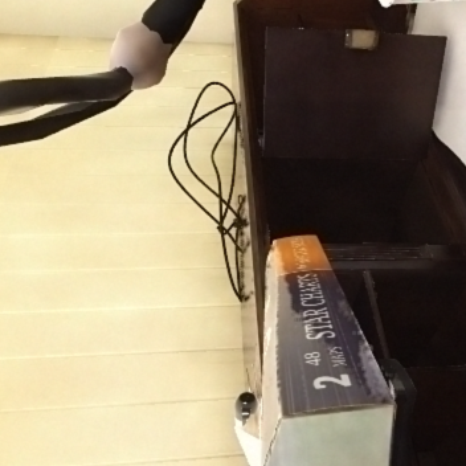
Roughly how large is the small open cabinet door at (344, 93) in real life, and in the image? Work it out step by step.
Actual size ≈ 22.2 cm
Edges: (264, 91), (436, 96)
Size in the image = √((436 - 264)² + (96 - 91)²) = 172 px
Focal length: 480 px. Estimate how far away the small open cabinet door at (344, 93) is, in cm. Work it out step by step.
Distance = focal length · actual size / size in the image = 480 · 22.2 / 172 = 62.0 cm
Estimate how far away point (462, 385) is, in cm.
48.7
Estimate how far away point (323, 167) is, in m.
0.667
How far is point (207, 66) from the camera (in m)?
1.285
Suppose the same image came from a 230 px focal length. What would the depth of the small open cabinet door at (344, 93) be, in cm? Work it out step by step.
Distance = focal length · actual size / size in the image = 230 · 22.2 / 172 = 29.7 cm
